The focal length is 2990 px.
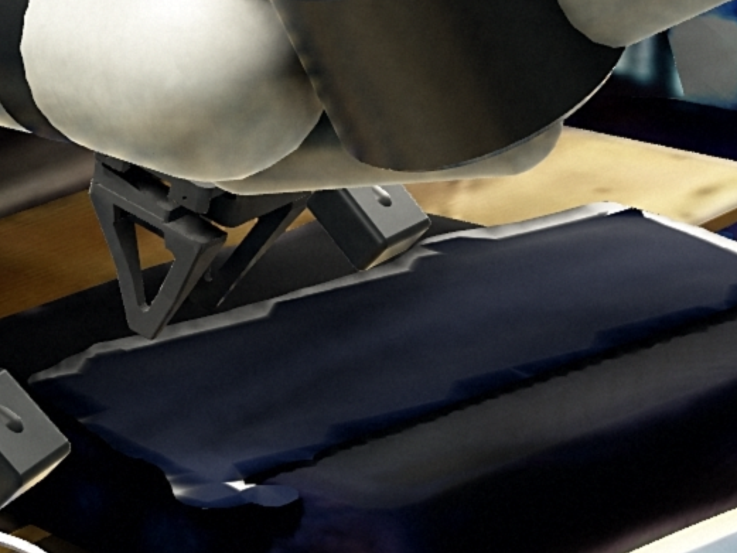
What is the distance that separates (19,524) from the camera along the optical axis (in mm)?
1568

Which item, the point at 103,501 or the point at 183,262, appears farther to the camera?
the point at 103,501

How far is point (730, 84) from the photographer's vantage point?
242.8 cm

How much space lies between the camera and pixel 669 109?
97.81 inches

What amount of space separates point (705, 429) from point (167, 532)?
0.923 feet

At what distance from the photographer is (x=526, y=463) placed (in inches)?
57.15

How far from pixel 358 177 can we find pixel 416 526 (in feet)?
1.866

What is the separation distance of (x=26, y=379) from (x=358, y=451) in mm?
206

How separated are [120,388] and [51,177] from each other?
66.4cm

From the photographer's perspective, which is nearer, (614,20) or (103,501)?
(614,20)

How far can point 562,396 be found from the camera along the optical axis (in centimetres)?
153.1

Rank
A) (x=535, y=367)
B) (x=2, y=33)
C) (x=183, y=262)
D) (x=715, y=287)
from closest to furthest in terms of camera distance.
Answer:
(x=2, y=33) → (x=183, y=262) → (x=535, y=367) → (x=715, y=287)

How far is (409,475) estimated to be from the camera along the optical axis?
56.48 inches

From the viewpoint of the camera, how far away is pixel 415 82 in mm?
787

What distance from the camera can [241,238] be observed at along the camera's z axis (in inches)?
80.12

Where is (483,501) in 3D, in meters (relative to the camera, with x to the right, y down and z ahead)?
(0.055, 0.107, 1.423)

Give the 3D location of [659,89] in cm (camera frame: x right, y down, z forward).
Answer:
(23.9, -15.3, 245.0)
